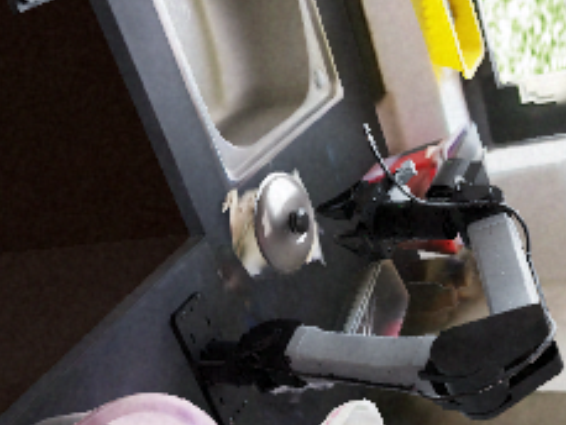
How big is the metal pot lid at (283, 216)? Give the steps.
Physical size: about 16.1 cm
Opposite edges: (283, 172), (283, 274)
Apparent size = 274 - 172 = 102 px
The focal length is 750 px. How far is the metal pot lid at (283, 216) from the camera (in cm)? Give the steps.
Distance = focal length * physical size / apparent size = 750 * 16.1 / 102 = 118.4 cm
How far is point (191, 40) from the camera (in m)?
1.377
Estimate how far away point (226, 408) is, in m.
1.071
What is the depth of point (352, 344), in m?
0.908
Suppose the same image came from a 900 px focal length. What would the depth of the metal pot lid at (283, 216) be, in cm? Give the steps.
Distance = focal length * physical size / apparent size = 900 * 16.1 / 102 = 142.1 cm
